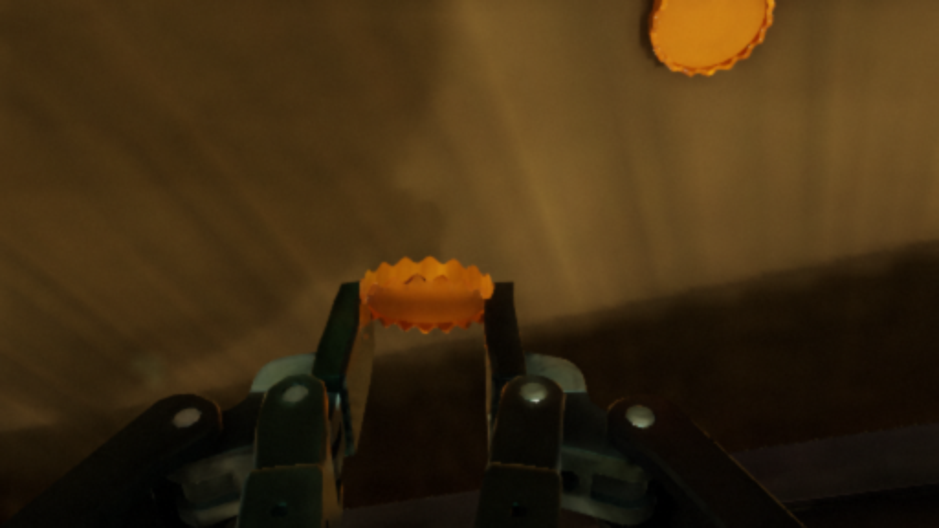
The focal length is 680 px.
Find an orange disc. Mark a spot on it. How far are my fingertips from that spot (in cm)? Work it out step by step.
Where the fingertips would meet: pixel (429, 313), depth: about 17.0 cm
Orange disc: pixel (420, 283), depth: about 15.3 cm
Ahead = object depth - fingertip depth = 15.3 - 17.0 = -1.7 cm
Right of the fingertips: about -0.1 cm
Down from the fingertips: about -0.8 cm
Straight-line distance = sqrt(ahead^2 + right^2 + down^2) = sqrt((-1.7)^2 + (-0.1)^2 + (-0.8)^2) = 1.9 cm
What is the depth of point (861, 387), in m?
0.338
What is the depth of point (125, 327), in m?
0.297
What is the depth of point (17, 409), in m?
0.350
